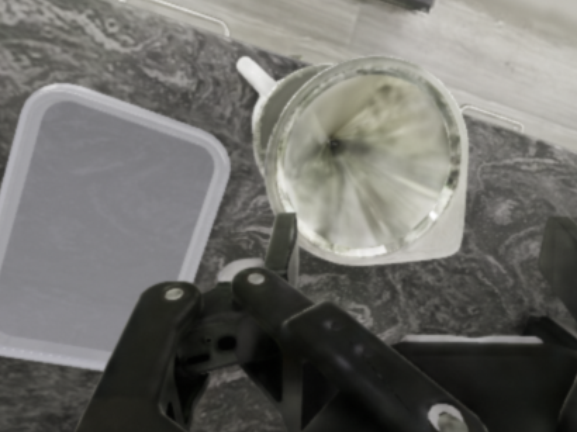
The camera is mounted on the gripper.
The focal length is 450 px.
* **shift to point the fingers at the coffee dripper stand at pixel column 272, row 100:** left: 6.9 cm, up: 1.7 cm
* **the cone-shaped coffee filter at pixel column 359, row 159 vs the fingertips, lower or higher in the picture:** higher
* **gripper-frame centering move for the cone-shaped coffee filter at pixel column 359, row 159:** left: 1.3 cm, down: 1.9 cm
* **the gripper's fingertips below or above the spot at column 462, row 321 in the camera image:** above
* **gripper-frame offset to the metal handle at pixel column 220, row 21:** left: 14.7 cm, up: 5.4 cm, forward: 34.7 cm
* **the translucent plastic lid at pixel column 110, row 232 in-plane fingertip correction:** left: 21.2 cm, down: 9.8 cm
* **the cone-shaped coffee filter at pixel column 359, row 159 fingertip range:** 12.7 cm
